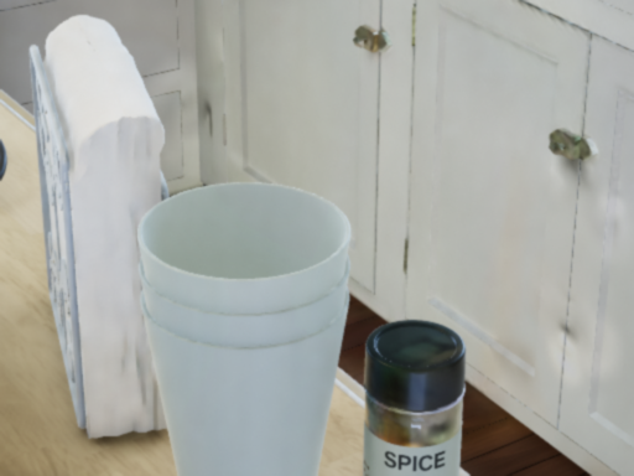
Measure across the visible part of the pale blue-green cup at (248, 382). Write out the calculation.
Real size ≈ 7.5 cm
Edges: (158, 384), (334, 381)
Size in the image = sqrt((334 - 158)^2 + (384 - 381)^2) = 176 px
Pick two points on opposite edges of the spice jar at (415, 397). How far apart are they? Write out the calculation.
Real size ≈ 4.3 cm
Edges: (365, 397), (463, 398)
Size in the image = sqrt((463 - 365)^2 + (398 - 397)^2) = 98 px
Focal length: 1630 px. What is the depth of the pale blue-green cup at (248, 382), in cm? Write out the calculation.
Depth = focal length * real size / size in the image = 1630 * 7.5 / 176 = 69.5 cm
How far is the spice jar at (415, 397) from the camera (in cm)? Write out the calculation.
Depth = focal length * real size / size in the image = 1630 * 4.3 / 98 = 71.5 cm
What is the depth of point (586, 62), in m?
1.989
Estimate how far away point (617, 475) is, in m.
2.151
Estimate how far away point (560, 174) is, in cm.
208.8
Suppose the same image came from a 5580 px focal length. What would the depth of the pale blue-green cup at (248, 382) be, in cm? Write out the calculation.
Depth = focal length * real size / size in the image = 5580 * 7.5 / 176 = 237.8 cm
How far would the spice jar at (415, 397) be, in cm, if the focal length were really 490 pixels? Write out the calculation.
Depth = focal length * real size / size in the image = 490 * 4.3 / 98 = 21.5 cm
